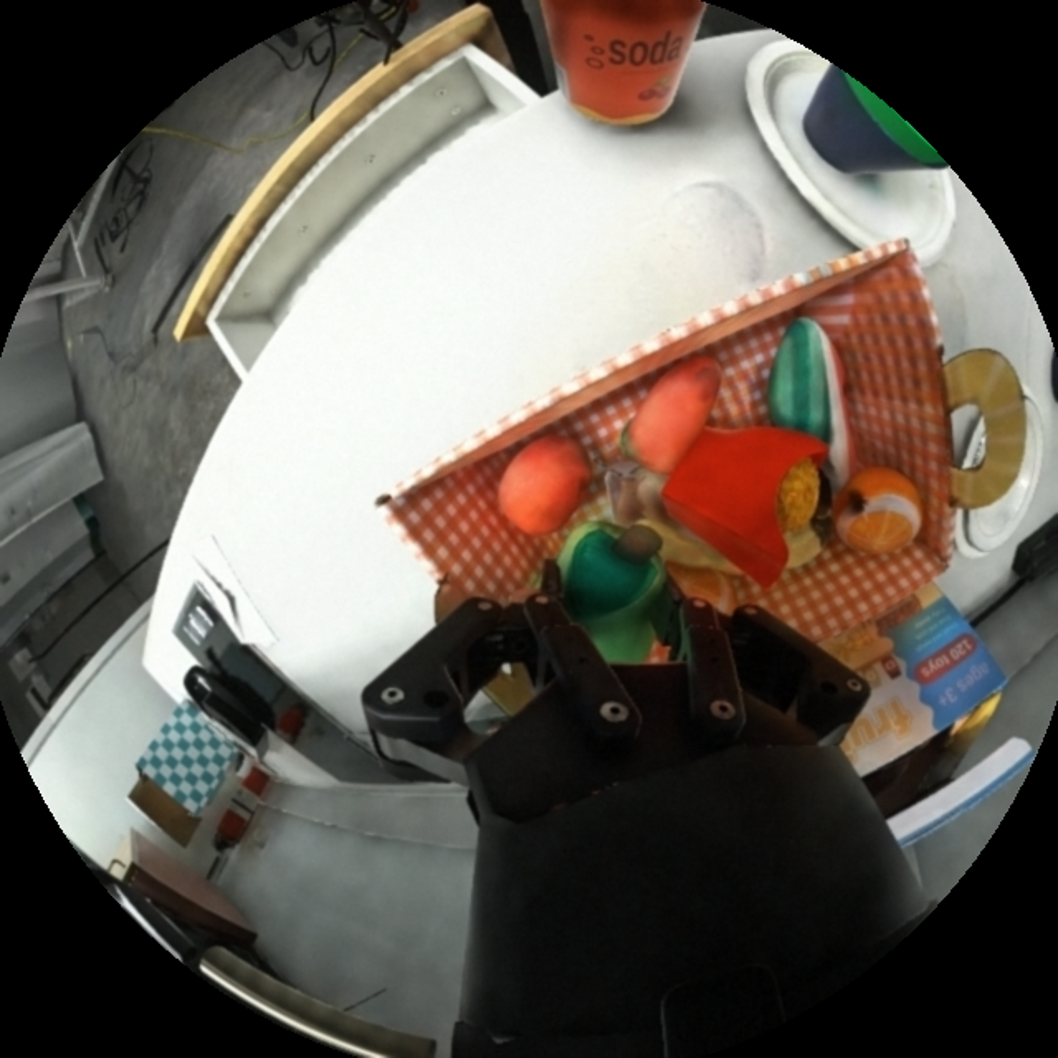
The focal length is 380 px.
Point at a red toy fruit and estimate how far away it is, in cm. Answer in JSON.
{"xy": [533, 491], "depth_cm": 18.7}
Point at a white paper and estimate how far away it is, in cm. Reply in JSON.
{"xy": [228, 594], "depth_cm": 37.9}
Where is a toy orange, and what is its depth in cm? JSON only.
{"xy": [885, 526], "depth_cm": 13.8}
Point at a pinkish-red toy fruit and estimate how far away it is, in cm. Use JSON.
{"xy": [680, 417], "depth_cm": 16.2}
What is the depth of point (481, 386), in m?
0.223
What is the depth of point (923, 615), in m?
0.168
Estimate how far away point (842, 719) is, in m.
0.071
